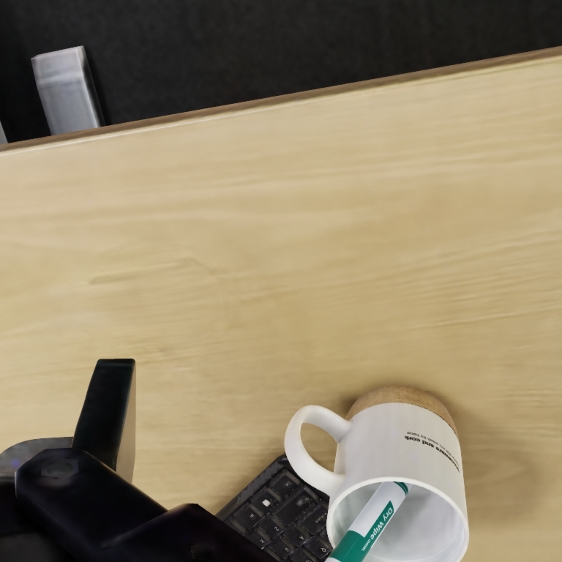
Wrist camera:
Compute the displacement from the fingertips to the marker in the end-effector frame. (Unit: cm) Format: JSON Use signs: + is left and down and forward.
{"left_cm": -7.4, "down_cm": 25.0, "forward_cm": 28.7}
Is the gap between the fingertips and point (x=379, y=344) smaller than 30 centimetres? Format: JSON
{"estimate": false}
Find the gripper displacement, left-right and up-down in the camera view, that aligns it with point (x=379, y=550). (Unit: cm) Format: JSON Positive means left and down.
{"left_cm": -8.9, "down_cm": 27.8}
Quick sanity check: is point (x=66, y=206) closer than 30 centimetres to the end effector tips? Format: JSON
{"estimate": false}
